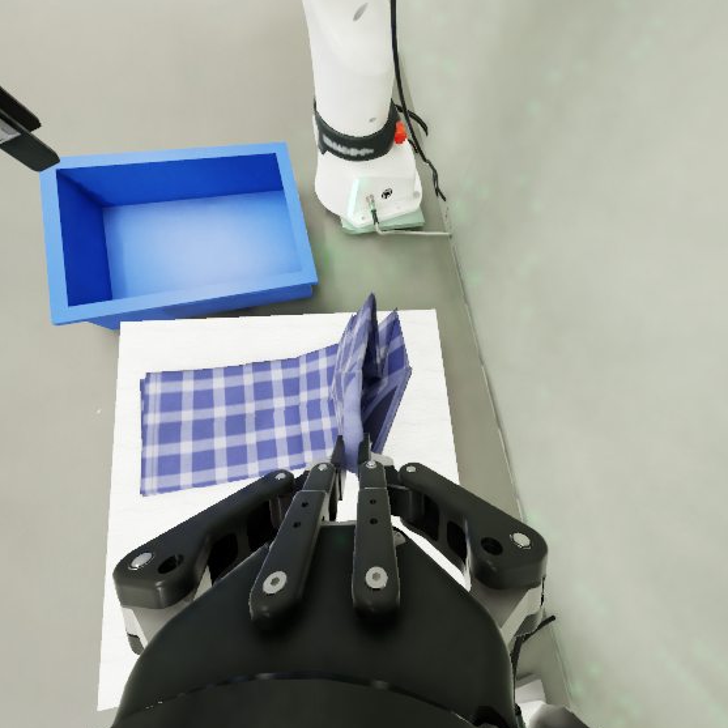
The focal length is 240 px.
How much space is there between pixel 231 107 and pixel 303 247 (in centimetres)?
42.2

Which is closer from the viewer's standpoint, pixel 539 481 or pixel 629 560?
pixel 629 560

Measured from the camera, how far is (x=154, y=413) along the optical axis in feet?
1.09

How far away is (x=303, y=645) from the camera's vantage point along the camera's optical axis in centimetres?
5.2

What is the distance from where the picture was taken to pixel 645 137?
20.7cm

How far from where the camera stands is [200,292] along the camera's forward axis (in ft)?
1.28

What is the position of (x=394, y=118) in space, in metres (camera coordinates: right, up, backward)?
(0.050, 0.384, -0.386)

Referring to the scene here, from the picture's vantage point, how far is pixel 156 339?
0.36m

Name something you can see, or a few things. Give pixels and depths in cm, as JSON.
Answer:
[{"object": "tub", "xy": [145, 250], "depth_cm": 47.3}]

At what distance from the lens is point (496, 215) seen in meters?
0.40

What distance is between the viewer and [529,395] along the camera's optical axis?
38.3 cm

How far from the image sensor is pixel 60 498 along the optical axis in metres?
0.40

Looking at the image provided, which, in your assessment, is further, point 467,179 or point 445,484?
point 467,179

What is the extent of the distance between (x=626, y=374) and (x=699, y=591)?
0.21 metres

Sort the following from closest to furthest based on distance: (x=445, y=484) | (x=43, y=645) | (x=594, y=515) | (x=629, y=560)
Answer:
(x=445, y=484) → (x=629, y=560) → (x=594, y=515) → (x=43, y=645)

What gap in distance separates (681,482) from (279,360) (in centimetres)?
46.5

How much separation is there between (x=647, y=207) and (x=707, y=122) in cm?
5.4

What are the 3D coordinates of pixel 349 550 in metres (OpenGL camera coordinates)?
(-0.004, -0.058, -0.074)
